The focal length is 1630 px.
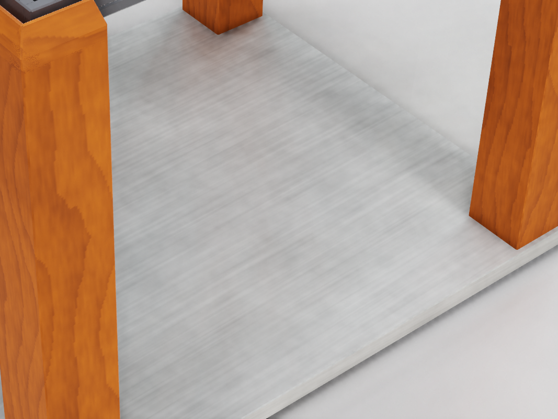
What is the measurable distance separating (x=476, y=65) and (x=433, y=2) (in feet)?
0.122

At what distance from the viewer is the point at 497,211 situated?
0.437 meters

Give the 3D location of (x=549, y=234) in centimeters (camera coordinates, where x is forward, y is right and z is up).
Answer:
(44.2, 7.4, -0.7)

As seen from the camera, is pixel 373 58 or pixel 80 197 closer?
pixel 80 197

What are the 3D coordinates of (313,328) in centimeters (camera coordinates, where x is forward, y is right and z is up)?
(41.1, 0.9, -3.0)

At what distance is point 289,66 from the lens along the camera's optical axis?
0.498 meters

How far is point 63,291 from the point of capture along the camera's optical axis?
321 millimetres

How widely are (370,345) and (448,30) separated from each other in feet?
0.514

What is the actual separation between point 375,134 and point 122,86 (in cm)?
7.8

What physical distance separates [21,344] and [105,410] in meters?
0.028

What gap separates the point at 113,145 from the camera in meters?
0.465

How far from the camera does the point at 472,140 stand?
19.12 inches

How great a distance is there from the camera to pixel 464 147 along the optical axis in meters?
0.483

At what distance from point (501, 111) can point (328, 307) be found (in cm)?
6.7

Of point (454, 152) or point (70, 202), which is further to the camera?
point (454, 152)

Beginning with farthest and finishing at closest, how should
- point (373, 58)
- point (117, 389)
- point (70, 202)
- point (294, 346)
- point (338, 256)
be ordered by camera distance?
point (373, 58), point (338, 256), point (294, 346), point (117, 389), point (70, 202)

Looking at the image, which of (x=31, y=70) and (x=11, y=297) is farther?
(x=11, y=297)

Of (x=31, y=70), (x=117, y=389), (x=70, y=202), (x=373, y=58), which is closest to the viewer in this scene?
(x=31, y=70)

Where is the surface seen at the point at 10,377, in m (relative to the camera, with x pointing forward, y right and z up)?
(0.346, -0.057, -0.036)

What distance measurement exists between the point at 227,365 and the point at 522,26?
0.361 feet

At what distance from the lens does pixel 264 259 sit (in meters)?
0.430

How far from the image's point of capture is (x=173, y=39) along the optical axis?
50.7cm

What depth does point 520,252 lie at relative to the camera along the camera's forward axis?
0.436 metres
